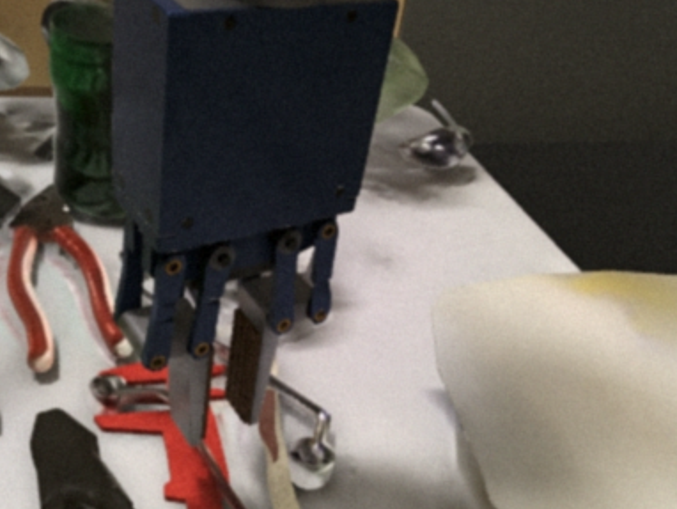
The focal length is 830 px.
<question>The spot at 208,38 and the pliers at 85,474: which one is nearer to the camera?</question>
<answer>the spot at 208,38</answer>
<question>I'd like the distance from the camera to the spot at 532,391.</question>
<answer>39.5 centimetres</answer>
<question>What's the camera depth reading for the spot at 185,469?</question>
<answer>39.4 centimetres</answer>
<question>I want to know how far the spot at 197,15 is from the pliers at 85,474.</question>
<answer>23.1 centimetres</answer>
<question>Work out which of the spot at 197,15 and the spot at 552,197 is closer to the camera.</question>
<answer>the spot at 197,15</answer>
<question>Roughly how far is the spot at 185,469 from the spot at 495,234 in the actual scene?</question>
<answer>32.8 centimetres</answer>
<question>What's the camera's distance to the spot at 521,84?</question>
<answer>89.9 centimetres</answer>
